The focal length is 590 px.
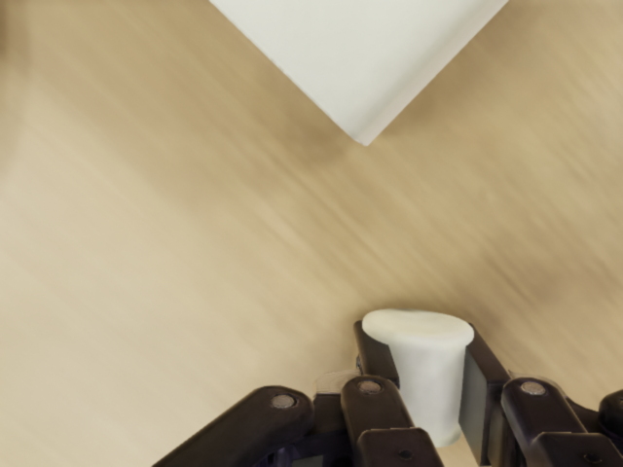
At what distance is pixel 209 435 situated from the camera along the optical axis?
105mm

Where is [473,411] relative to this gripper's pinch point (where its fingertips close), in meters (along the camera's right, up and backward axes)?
(0.010, -0.008, 0.028)

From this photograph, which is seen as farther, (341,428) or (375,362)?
(375,362)

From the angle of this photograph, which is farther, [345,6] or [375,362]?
[375,362]

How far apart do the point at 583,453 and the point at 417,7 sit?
77 millimetres

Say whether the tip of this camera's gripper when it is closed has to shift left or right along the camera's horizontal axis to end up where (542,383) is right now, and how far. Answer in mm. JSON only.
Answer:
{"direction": "right", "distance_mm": 20}

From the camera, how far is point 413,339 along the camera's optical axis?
0.146m

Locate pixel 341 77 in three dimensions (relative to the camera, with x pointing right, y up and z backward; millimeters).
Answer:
(5, 26, -100)

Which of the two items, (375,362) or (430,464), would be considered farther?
(375,362)

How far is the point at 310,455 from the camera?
115mm

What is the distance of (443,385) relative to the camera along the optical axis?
149 millimetres

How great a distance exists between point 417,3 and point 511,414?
8.0 cm

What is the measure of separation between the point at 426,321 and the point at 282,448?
65mm

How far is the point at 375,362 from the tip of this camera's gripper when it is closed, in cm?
3.4

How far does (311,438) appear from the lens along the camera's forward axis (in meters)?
0.114

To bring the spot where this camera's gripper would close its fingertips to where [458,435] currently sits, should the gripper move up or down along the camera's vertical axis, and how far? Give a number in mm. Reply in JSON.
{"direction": "down", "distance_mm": 20}

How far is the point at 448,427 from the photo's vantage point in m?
0.153

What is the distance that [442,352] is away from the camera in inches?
5.74

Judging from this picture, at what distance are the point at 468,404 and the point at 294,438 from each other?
0.055m

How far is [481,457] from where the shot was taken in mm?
135

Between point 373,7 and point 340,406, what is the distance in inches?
3.11

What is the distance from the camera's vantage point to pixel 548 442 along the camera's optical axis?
98 mm

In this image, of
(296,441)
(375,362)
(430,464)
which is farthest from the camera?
(375,362)

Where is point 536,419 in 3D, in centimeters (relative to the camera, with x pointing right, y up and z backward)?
(4.2, -3.5, -11.2)

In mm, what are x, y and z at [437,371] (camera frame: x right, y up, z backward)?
(31, -34, -147)

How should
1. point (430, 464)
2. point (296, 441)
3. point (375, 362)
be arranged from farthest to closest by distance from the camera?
point (375, 362)
point (296, 441)
point (430, 464)

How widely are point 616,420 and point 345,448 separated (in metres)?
0.053
